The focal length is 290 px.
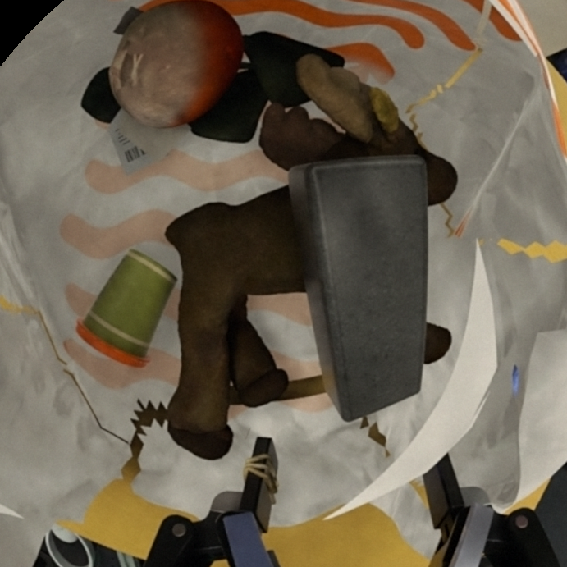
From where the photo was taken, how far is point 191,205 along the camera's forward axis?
0.183m

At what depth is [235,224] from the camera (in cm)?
12.9

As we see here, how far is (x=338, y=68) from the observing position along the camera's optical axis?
0.363 ft

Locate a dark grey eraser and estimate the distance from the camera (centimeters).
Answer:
[385, 303], 11.4 centimeters

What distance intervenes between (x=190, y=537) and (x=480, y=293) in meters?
0.107

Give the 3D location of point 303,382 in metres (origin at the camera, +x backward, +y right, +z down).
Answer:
(-0.195, 0.013, 0.069)

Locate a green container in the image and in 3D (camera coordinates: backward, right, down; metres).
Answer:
[131,322], at (-0.138, -0.080, 0.017)

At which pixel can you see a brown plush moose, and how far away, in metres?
(236,260), 0.128 metres

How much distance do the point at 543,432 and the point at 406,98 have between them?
24.6 cm

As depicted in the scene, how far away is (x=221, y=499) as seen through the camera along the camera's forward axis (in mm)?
86

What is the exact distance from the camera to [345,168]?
0.303 feet

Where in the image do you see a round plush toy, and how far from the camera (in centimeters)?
(169, 57), 10.2 centimeters

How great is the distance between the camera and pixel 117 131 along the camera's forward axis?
147mm

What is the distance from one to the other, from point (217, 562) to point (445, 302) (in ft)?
0.967

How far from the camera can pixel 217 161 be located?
0.612 ft

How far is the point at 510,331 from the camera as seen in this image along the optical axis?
13.8cm

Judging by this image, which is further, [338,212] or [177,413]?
[177,413]

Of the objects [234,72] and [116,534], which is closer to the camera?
[234,72]

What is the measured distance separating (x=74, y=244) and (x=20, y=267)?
0.046 m

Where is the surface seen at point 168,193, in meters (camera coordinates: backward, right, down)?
(-0.181, -0.078, -0.061)

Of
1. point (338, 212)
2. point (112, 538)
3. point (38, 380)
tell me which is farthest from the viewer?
point (112, 538)
